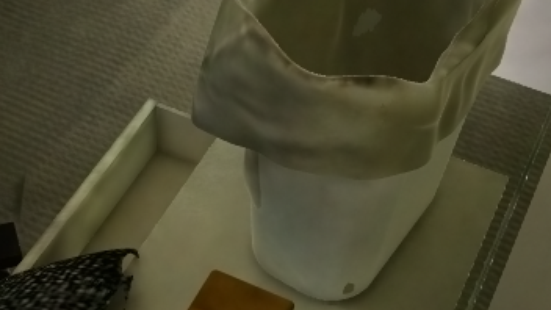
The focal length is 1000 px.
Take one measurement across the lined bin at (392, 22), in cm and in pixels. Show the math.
Physical size ≈ 21.6 cm
Opposite edges: (217, 13), (458, 133)
Size in the image = √((458 − 217)² + (133 − 13)²) = 269 px
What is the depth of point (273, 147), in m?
0.766
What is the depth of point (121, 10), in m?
2.211
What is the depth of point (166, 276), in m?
0.949
